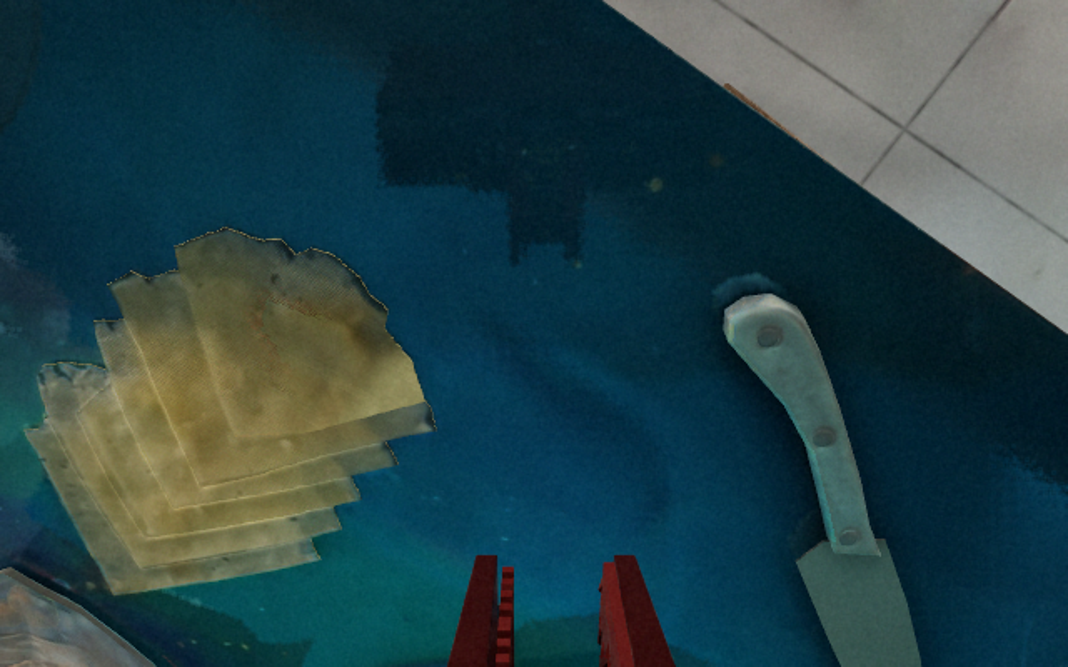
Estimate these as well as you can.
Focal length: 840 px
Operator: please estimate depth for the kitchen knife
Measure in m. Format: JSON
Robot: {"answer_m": 0.276}
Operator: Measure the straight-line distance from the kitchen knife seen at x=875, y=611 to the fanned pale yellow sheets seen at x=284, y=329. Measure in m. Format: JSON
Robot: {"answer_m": 0.208}
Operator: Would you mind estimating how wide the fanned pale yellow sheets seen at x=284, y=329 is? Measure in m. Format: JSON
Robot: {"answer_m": 0.052}
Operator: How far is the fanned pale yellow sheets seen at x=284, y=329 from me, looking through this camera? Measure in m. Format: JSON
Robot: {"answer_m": 0.240}
